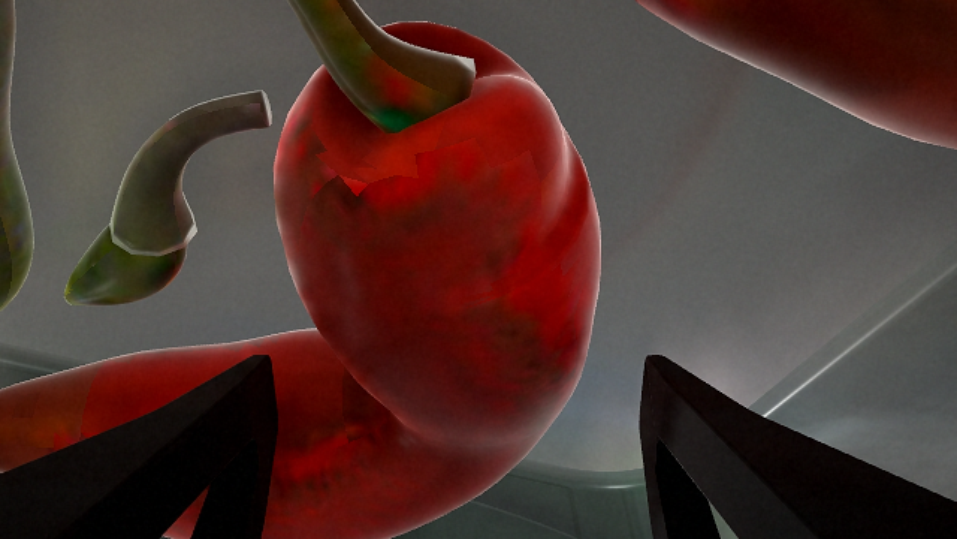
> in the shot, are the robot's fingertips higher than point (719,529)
Yes.
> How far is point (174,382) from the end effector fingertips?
About 2.0 in.
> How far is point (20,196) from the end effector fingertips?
About 3.0 in.
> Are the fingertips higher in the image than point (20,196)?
No.
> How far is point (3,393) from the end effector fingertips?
About 3.4 in.
